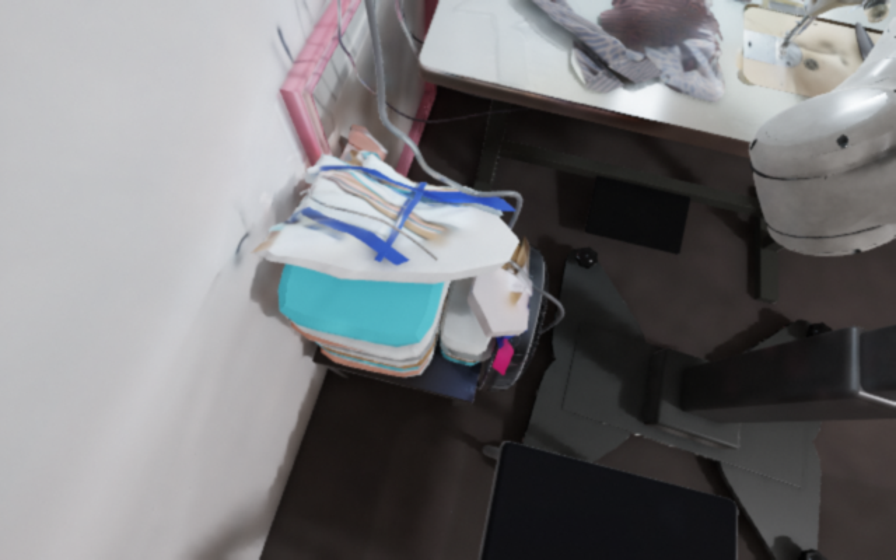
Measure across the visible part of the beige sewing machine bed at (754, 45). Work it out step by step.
Actual span ≈ 5.6 cm
Opposite edges: (743, 43), (776, 50)
Apparent span = √((776 - 743)² + (50 - 43)²) = 34 px
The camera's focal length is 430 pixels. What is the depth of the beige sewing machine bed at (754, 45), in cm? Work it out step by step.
Depth = focal length × actual span / apparent span = 430 × 5.6 / 34 = 70.8 cm
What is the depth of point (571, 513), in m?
0.73
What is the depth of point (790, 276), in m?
1.41
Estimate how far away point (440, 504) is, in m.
1.14
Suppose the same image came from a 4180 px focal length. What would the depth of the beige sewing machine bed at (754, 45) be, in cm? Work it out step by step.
Depth = focal length × actual span / apparent span = 4180 × 5.6 / 34 = 688.5 cm
